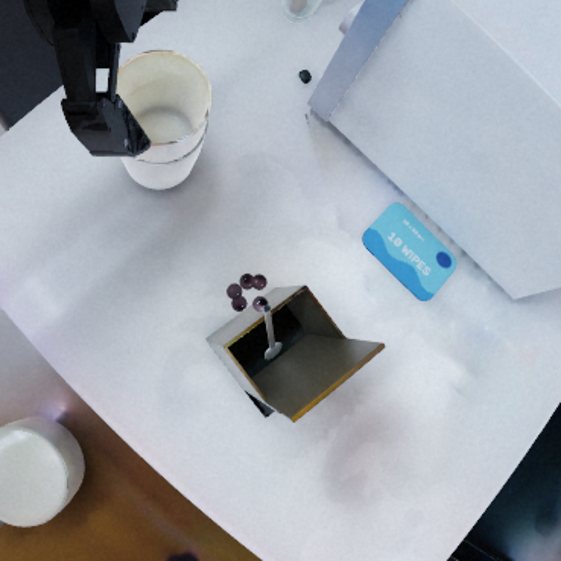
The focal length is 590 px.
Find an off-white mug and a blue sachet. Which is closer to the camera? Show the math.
Off-white mug: pixel (70, 443), depth ≈ 43.9 cm
Blue sachet: pixel (423, 271), depth ≈ 58.9 cm
Compare the depths: 43.9 < 58.9
Closer to the camera: off-white mug
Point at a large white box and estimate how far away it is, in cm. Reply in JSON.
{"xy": [450, 79], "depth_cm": 43.0}
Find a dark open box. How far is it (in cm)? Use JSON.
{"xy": [307, 373], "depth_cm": 42.9}
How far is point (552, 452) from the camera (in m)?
0.892
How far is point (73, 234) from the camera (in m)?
0.494
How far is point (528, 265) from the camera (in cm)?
53.9
